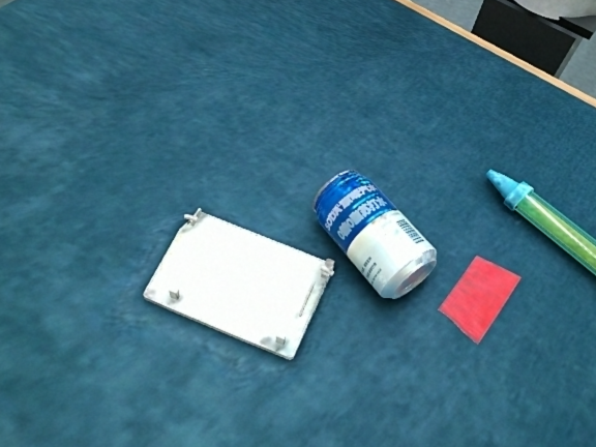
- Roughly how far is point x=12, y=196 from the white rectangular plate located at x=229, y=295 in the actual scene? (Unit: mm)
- Approx. 243 millimeters.
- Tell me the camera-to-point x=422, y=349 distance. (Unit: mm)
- Approx. 495 millimeters.
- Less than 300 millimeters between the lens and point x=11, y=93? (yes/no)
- No.
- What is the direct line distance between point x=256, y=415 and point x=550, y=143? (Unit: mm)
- Approx. 456 millimeters.
